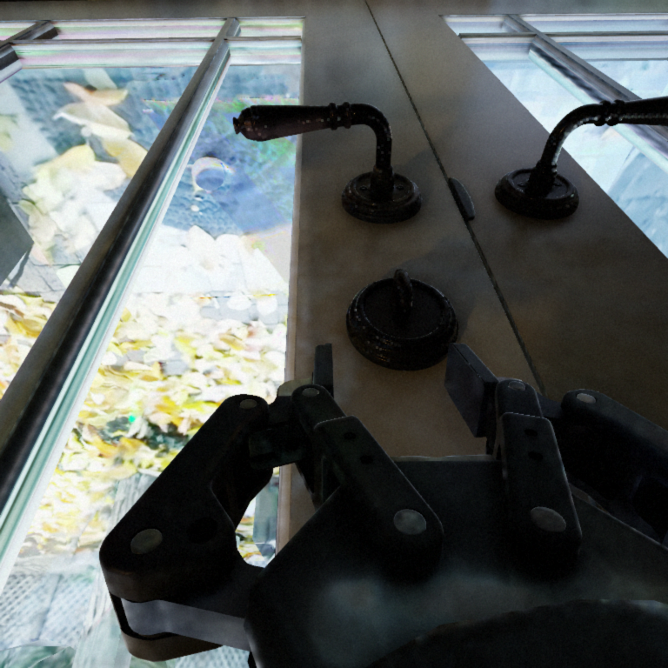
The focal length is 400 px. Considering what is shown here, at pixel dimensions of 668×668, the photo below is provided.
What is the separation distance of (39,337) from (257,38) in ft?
2.193

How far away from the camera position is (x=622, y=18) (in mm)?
796

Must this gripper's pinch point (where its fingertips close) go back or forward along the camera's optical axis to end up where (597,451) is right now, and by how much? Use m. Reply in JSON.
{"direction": "back", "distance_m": 0.048}

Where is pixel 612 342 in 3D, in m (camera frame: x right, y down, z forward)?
(0.162, 0.005, 0.231)

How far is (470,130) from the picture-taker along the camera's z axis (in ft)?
1.391

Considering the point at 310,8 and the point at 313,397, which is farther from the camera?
the point at 310,8

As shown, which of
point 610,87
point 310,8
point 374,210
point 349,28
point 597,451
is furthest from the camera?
point 310,8

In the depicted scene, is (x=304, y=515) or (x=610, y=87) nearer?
(x=304, y=515)

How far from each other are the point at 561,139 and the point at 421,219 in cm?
11.5

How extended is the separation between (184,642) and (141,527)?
0.024 meters

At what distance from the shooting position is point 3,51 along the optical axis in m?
0.643

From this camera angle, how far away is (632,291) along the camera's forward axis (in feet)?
0.849

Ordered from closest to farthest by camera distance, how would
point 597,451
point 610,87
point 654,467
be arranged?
point 654,467
point 597,451
point 610,87

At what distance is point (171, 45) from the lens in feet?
2.196

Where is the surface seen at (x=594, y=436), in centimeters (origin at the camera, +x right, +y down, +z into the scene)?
(7.6, 3.0, 11.6)

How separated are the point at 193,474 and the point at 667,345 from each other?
26.5 cm

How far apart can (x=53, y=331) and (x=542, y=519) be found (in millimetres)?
265

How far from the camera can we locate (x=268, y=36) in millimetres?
677

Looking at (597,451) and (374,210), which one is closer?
(597,451)

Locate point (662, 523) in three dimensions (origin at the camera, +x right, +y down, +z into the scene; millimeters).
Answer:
(83, 48, 101)

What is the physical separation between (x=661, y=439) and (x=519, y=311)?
155 millimetres

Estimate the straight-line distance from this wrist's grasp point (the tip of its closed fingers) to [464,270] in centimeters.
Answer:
13.1

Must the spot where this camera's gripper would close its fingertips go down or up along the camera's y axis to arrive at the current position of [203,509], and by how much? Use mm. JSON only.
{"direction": "down", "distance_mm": 24}

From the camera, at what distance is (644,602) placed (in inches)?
1.67

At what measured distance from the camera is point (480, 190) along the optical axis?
34.4cm

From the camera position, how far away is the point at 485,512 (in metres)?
0.082

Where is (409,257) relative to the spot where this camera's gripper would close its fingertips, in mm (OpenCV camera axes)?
(30, -66, 110)
